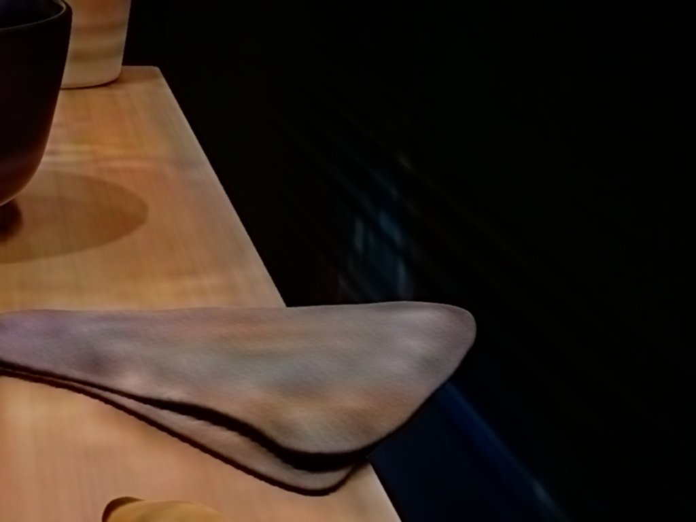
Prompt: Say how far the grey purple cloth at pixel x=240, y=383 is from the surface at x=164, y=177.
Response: 266 millimetres

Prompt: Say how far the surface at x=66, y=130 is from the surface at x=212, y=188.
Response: 124 millimetres

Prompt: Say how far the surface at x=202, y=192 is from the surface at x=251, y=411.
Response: 265 millimetres

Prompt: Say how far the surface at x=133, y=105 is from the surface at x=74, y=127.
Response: 61 millimetres

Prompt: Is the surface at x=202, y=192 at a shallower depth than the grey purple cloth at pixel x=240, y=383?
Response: no

